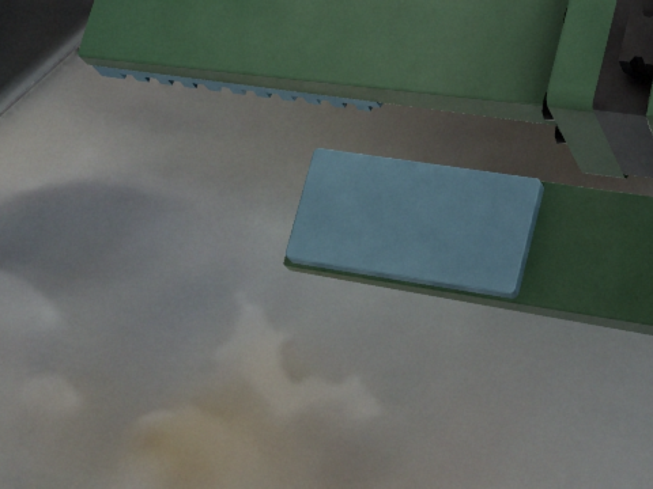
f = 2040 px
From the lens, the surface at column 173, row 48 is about 30 cm away.
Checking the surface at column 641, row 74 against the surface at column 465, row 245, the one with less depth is the surface at column 641, row 74.
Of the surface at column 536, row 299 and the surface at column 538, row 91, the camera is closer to the surface at column 538, row 91.
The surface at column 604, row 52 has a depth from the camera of 25 cm.
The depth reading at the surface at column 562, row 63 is 25 cm.
